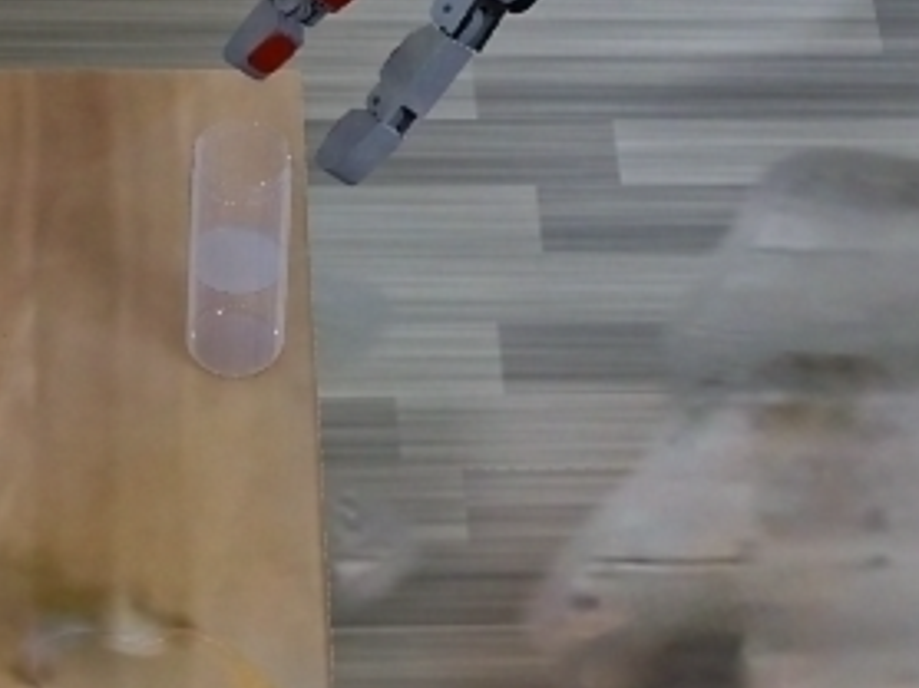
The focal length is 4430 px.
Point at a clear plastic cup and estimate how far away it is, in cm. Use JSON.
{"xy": [223, 183], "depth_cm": 295.8}
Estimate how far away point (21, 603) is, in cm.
291.6
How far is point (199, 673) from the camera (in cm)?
288.5
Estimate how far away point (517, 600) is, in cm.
392.0
